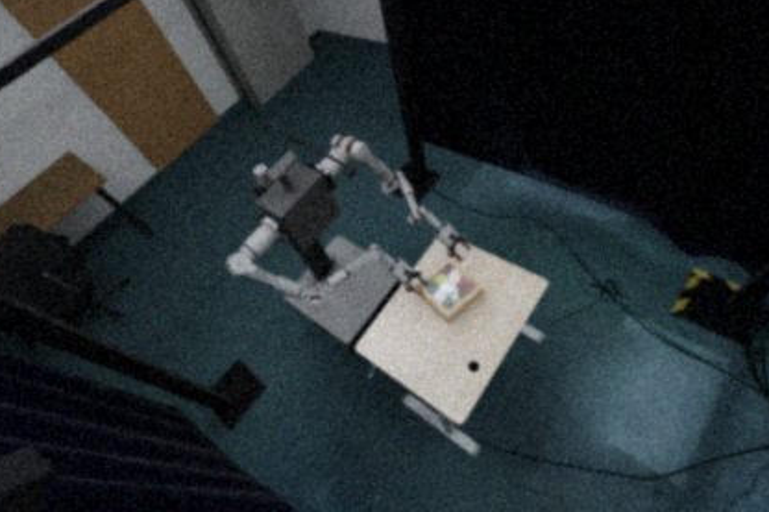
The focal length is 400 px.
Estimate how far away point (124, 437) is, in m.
1.67
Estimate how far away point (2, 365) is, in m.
1.59
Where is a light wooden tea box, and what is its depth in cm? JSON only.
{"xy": [448, 291], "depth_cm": 192.0}
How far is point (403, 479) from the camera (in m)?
2.19
